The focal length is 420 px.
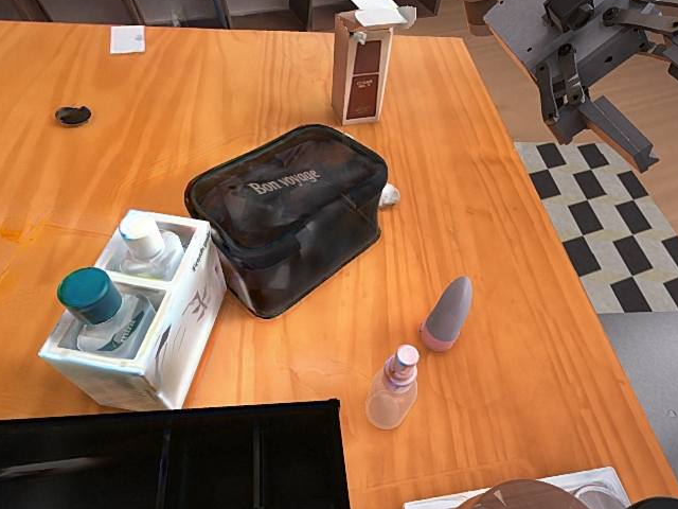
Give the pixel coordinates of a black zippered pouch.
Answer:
(268,217)

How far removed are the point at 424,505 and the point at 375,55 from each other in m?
0.46

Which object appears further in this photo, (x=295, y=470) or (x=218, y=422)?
(x=295, y=470)

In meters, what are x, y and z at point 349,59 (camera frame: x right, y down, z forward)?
(0.012, -0.230, 0.490)

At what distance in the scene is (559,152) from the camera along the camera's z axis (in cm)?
176.3

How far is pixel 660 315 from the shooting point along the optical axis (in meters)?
0.80

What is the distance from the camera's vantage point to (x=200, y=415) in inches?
5.58

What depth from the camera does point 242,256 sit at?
319 mm

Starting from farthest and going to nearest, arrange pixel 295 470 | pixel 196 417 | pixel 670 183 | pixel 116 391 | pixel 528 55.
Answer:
pixel 670 183, pixel 528 55, pixel 116 391, pixel 295 470, pixel 196 417

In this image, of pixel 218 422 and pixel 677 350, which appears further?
pixel 677 350

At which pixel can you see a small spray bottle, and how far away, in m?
(390, 413), 0.298 m

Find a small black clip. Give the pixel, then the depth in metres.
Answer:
[75,117], 0.530 metres

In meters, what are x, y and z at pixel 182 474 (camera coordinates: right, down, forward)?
(-0.058, 0.082, 0.159)

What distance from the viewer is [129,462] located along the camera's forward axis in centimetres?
17.6

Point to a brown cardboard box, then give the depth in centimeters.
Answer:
(362, 81), 51.9 centimeters

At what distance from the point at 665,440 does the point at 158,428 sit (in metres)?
0.81

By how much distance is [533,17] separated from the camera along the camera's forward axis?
34.1cm

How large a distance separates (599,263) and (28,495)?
1603 millimetres

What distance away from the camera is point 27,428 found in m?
0.13

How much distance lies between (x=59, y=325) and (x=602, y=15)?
0.43 meters

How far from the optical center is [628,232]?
4.936ft
